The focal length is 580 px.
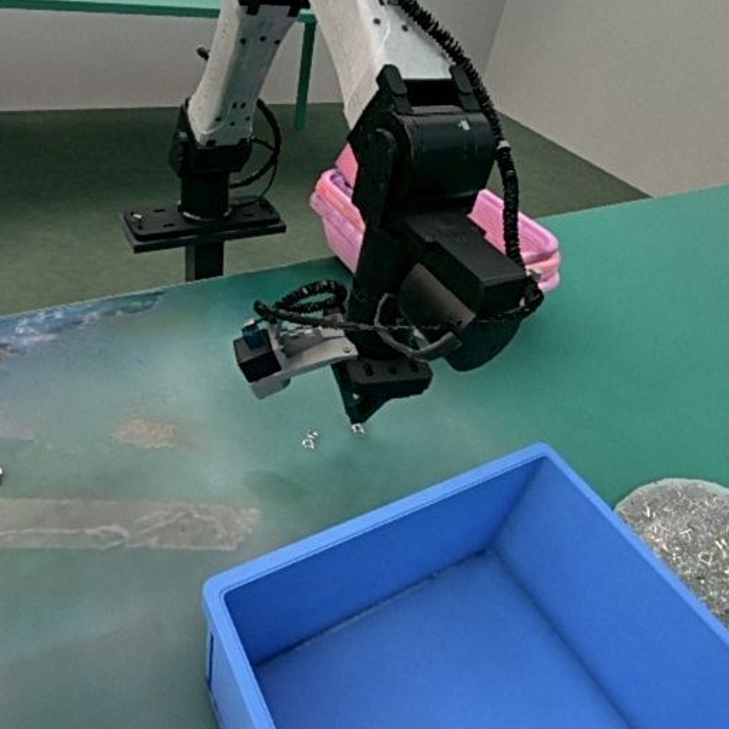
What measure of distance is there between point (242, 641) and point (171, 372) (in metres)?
0.299

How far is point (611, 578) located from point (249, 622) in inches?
9.07

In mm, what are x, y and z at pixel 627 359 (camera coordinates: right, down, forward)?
(324, -8, 736)

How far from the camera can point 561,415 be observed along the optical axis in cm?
63.5

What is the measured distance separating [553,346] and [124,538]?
1.741 feet

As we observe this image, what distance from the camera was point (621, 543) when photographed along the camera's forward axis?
1.219 feet

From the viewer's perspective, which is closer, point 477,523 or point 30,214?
point 477,523

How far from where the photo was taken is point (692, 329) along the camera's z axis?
2.686ft

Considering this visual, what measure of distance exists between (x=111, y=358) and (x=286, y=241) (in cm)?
163.6

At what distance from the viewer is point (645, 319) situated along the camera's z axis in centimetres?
81.6

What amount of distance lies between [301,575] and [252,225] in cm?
55.4

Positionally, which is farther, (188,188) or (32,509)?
(188,188)

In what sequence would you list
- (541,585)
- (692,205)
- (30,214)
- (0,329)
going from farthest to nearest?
(30,214) → (692,205) → (0,329) → (541,585)

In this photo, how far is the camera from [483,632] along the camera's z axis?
430mm

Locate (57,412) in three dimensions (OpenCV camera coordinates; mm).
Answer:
(-277, 42, 506)

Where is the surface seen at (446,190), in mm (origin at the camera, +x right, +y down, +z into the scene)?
(51, -110, 363)

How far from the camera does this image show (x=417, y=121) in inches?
13.21

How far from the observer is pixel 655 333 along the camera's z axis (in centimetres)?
79.3

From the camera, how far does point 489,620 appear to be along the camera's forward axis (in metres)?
0.438

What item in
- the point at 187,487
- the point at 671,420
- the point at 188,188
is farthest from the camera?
the point at 188,188

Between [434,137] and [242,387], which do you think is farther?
[242,387]

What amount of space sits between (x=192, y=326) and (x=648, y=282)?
2.236ft

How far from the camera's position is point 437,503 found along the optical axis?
0.363 meters
